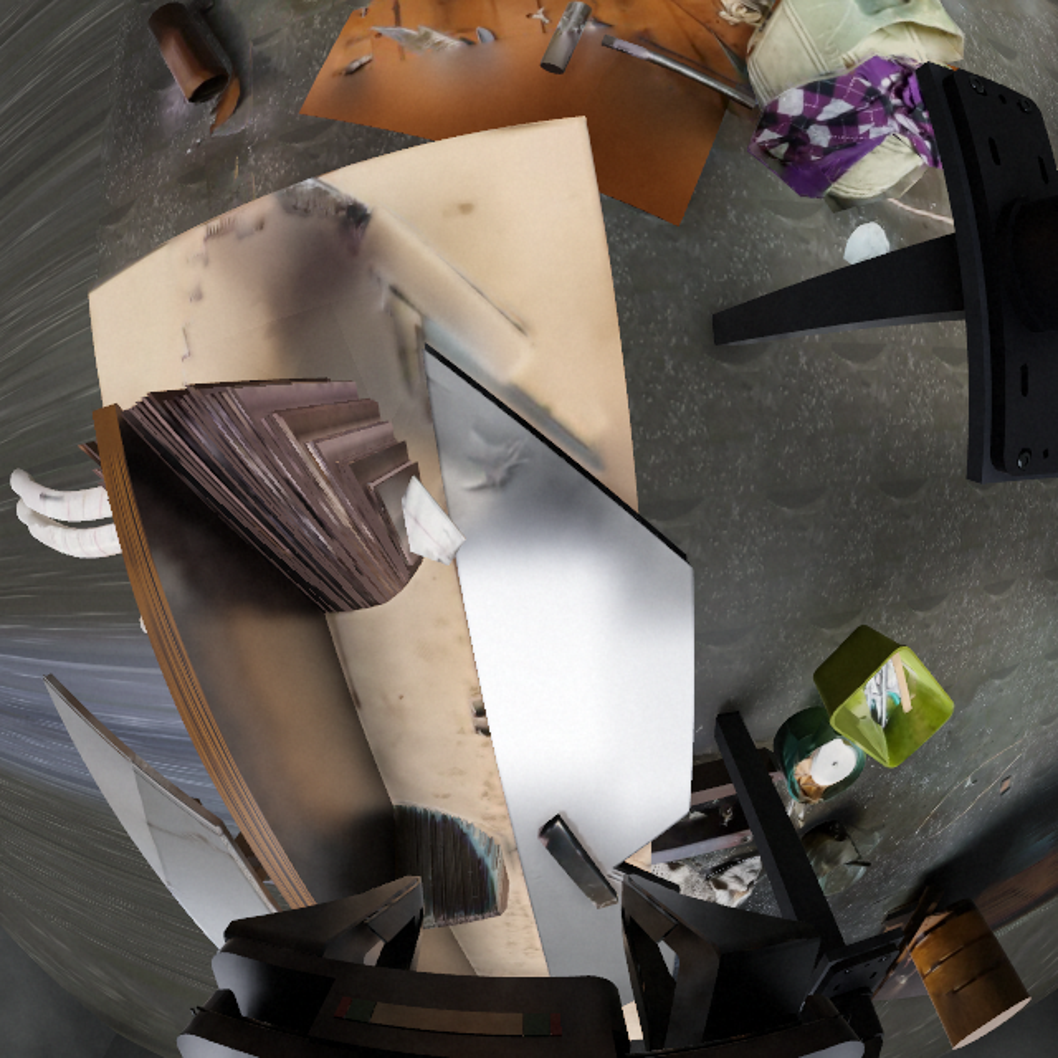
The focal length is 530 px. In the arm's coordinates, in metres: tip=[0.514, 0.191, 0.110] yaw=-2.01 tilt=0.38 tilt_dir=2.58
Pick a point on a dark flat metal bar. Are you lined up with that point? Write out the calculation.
Dark flat metal bar: at (599, 886)
Spot straight below the gripper: (535, 726)
Error right in the image: about 0.036 m
Error up in the image: about -0.115 m
Image right, in the arm's axes = (cos(yaw), sin(yaw)) = (cos(-2.01), sin(-2.01)) = (-0.425, -0.905)
Image up, in the arm's axes = (-sin(yaw), cos(yaw)) = (0.905, -0.425)
Move = error right * image right + error up * image up = 0.036 * (-0.425, -0.905) + (-0.115) * (0.905, -0.425) = (-0.119, 0.016) m
Target = tip + move = (0.514, 0.191) + (-0.119, 0.016) = (0.395, 0.207) m
Distance to move = sqrt((-0.119)^2 + 0.016^2) = 0.120 m
Lined up (within 0.02 m)? 0.120 >= 0.02, so no
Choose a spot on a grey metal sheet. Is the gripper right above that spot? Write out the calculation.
Grey metal sheet: at (612, 660)
Spot straight below the gripper: (535, 726)
Error right in the image: about 0.032 m
Error up in the image: about 0.035 m
Image right, in the arm's axes = (cos(yaw), sin(yaw)) = (cos(-2.01), sin(-2.01)) = (-0.425, -0.905)
Image up, in the arm's axes = (-sin(yaw), cos(yaw)) = (0.905, -0.425)
Move = error right * image right + error up * image up = 0.032 * (-0.425, -0.905) + 0.035 * (0.905, -0.425) = (0.018, -0.044) m
Target = tip + move = (0.514, 0.191) + (0.018, -0.044) = (0.532, 0.147) m
Distance to move = sqrt(0.018^2 + (-0.044)^2) = 0.048 m
Lined up (within 0.02 m)? 0.048 >= 0.02, so no
